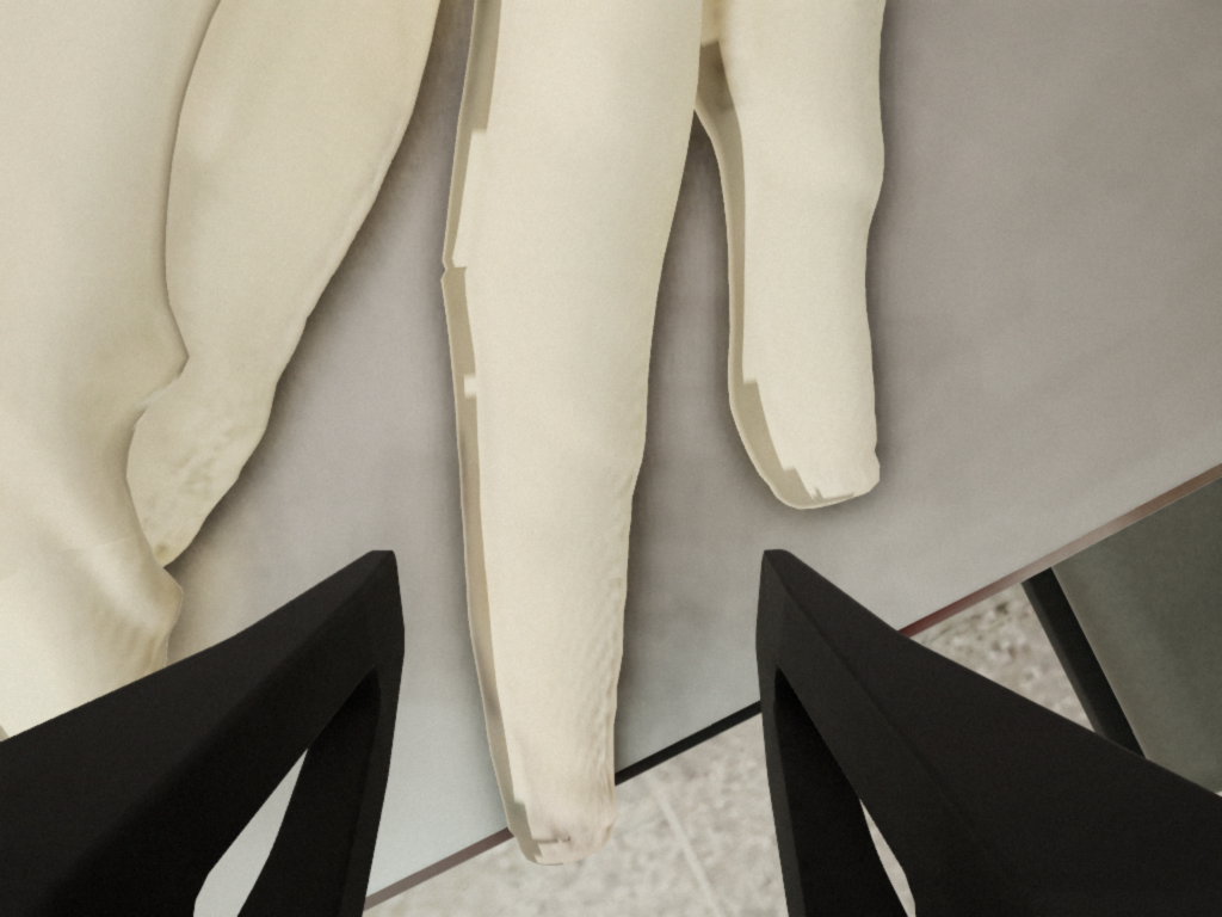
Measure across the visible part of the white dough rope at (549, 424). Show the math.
Physical size ≈ 3.1 cm
Edge pixels: (456, 414), (645, 435)
Size in pixels = √((645 − 456)² + (435 − 414)²) = 190 px
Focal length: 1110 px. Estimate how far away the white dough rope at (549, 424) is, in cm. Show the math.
Distance from the camera = focal length × physical size / size in pixels = 1110 × 3.1 / 190 = 18.1 cm
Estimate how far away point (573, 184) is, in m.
0.170
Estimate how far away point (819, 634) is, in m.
0.099
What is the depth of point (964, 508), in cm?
19.3
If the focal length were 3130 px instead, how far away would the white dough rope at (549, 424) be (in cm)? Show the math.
Distance from the camera = focal length × physical size / size in pixels = 3130 × 3.1 / 190 = 51.1 cm
